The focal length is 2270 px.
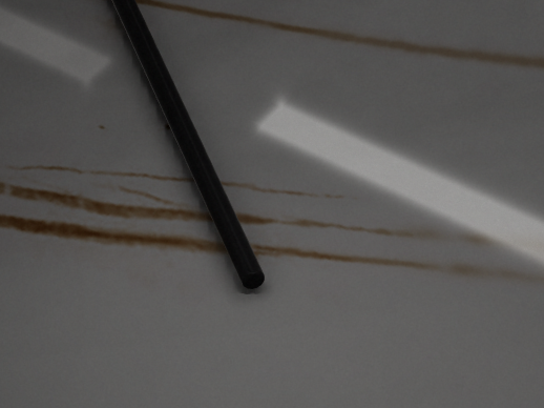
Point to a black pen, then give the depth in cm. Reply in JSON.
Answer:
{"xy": [206, 168], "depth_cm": 56.4}

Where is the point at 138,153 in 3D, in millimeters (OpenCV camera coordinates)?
(-34, -13, 578)

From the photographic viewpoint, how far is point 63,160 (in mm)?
577

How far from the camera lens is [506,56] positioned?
59.9cm

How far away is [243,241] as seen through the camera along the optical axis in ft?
1.794

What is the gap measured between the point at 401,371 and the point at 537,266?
47 mm

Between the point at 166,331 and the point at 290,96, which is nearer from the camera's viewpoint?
the point at 166,331

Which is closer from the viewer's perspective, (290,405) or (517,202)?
(290,405)

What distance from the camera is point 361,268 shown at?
547mm

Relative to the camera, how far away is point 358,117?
58.4cm

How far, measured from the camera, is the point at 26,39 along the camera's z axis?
2.003 feet

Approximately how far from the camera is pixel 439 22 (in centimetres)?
60.9

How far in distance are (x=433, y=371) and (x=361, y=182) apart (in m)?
0.064

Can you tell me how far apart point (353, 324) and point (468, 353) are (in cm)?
2.8

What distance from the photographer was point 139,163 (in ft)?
1.888

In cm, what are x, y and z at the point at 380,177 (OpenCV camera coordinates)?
(2.7, -0.7, 56.9)

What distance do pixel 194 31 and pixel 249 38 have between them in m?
0.015

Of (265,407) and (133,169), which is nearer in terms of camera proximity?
(265,407)
